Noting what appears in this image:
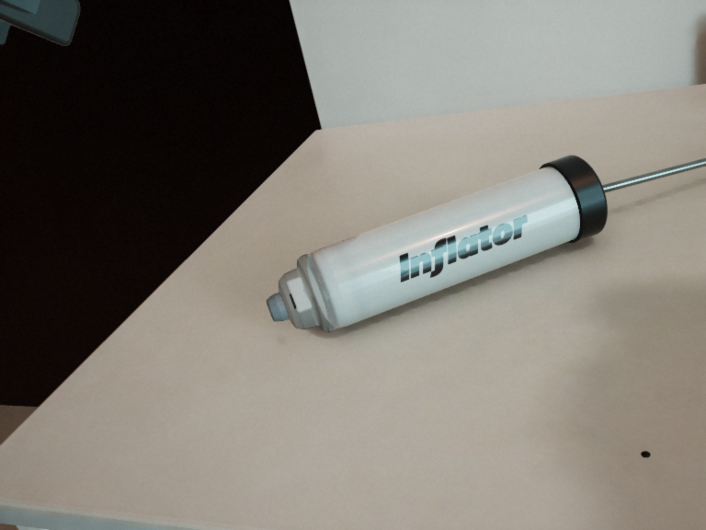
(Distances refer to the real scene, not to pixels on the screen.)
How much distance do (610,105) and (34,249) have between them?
1.30m

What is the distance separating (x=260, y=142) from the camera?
1.18 m

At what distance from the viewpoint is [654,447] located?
0.21 metres

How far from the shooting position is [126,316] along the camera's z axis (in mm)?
1493

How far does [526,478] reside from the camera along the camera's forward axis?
212 millimetres

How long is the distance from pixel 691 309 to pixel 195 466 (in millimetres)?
189

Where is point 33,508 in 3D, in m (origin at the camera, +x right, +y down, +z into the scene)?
(-0.112, 0.085, 0.251)

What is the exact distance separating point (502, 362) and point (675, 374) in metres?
0.06

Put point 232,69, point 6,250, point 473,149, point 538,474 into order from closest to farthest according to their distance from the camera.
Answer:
point 538,474, point 473,149, point 232,69, point 6,250

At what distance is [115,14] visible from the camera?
3.748 feet

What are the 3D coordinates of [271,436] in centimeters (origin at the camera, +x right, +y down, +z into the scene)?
(-2.9, 6.1, 25.5)

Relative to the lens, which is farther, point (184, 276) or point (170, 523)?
point (184, 276)

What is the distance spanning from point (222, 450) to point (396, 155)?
0.916 ft

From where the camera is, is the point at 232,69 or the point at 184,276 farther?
the point at 232,69

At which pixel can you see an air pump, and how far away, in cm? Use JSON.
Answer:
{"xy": [359, 260], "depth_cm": 29.1}

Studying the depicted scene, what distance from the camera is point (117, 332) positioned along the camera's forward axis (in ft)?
1.15

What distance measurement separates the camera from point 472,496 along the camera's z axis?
21.1 cm

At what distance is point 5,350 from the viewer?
1682 mm
